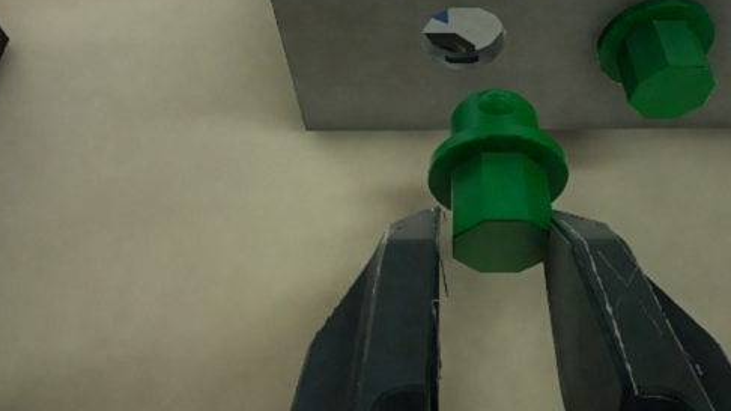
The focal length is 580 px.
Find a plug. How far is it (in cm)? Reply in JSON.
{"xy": [500, 194], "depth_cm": 9.5}
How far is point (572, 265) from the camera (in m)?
0.076
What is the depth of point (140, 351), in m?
0.122
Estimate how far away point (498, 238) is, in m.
0.095
